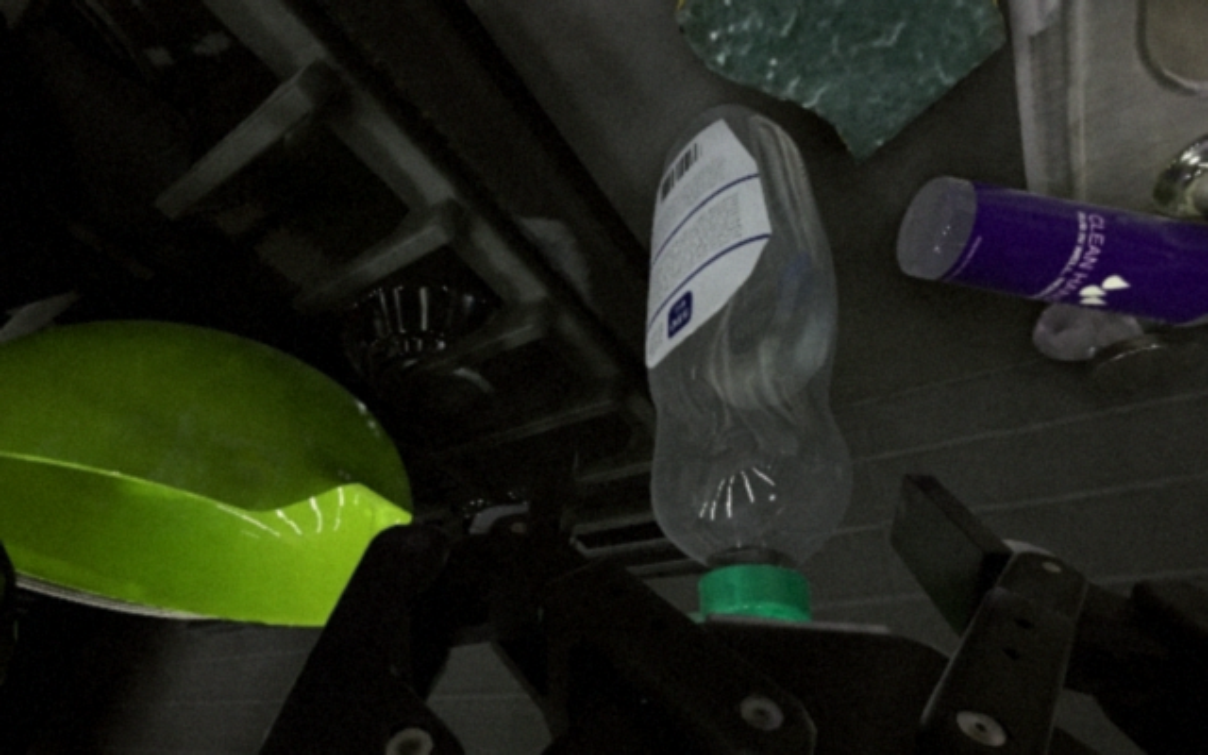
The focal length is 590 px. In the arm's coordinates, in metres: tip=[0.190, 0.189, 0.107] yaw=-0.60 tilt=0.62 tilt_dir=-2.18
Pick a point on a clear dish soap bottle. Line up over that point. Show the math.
Clear dish soap bottle: at (750, 338)
Where the gripper would land: (708, 133)
Offset right in the image ≈ 0.006 m
Offset up in the image ≈ 0.016 m (as if seen from straight overhead; perspective puts the point's pixel below the landing spot)
Image right, in the arm's axes = (cos(yaw), sin(yaw)) = (cos(-0.60), sin(-0.60)) = (0.825, -0.565)
Image up, in the arm's axes = (-sin(yaw), cos(yaw)) = (0.565, 0.825)
Move = offset right × image right + offset up × image up = 0.006 × (0.825, -0.565) + 0.016 × (0.565, 0.825) = (0.014, 0.010) m
Goal = tip + move = (0.190, 0.189) + (0.014, 0.010) = (0.204, 0.199) m
Length of the move = √(0.014² + 0.010²) = 0.017 m
Lined up before the move (within 0.02 m)? 0.017 < 0.02, so yes
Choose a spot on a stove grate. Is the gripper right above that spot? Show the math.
Stove grate: at (384, 134)
Where the gripper would land: (708, 133)
Offset right in the image ≈ -0.118 m
Offset up in the image ≈ 0.044 m
Image right, in the arm's axes = (cos(yaw), sin(yaw)) = (cos(-0.60), sin(-0.60)) = (0.825, -0.565)
Image up, in the arm's axes = (-sin(yaw), cos(yaw)) = (0.565, 0.825)
Move = offset right × image right + offset up × image up = -0.118 × (0.825, -0.565) + 0.044 × (0.565, 0.825) = (-0.072, 0.103) m
Goal = tip + move = (0.190, 0.189) + (-0.072, 0.103) = (0.118, 0.292) m
Length of the move = √((-0.072)² + 0.103²) = 0.126 m
Lined up (within 0.02 m)? 0.126 ≥ 0.02, so no
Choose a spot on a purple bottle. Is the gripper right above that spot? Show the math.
Purple bottle: at (1061, 234)
Where the gripper would land: (708, 133)
Offset right in the image ≈ 0.157 m
Offset up in the image ≈ -0.014 m
Image right, in the arm's axes = (cos(yaw), sin(yaw)) = (cos(-0.60), sin(-0.60)) = (0.825, -0.565)
Image up, in the arm's axes = (-sin(yaw), cos(yaw)) = (0.565, 0.825)
Move = offset right × image right + offset up × image up = 0.157 × (0.825, -0.565) + (-0.014) × (0.565, 0.825) = (0.122, -0.100) m
Goal = tip + move = (0.190, 0.189) + (0.122, -0.100) = (0.312, 0.089) m
Length of the move = √(0.122² + (-0.100)²) = 0.158 m
Lined up (within 0.02 m)? 0.158 ≥ 0.02, so no
